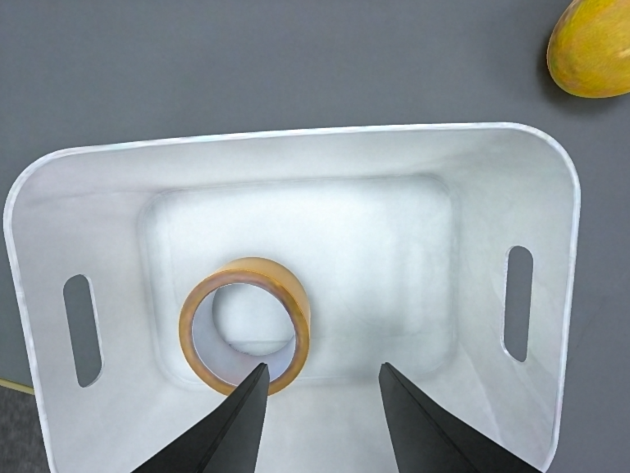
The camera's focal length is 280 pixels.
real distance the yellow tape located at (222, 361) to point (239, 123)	19 centimetres.
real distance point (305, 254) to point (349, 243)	4 centimetres.
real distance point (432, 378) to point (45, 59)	40 centimetres.
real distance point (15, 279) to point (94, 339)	13 centimetres.
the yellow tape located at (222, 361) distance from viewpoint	22 centimetres.
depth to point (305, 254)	23 centimetres.
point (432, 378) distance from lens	24 centimetres.
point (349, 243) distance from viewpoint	23 centimetres.
